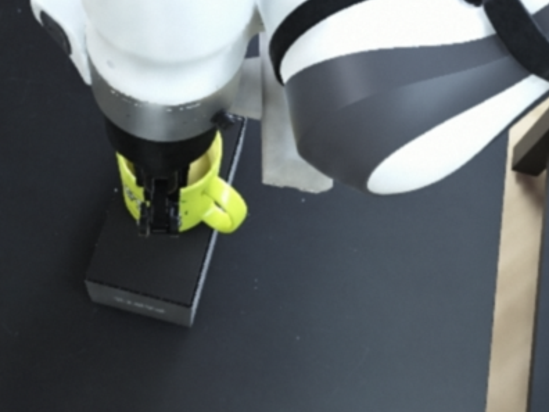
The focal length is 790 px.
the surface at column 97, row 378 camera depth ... 73.3 cm
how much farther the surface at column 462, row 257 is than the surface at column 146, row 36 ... 47.0 cm
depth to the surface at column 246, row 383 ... 74.7 cm
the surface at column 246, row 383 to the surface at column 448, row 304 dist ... 21.8 cm
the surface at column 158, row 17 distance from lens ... 33.7 cm
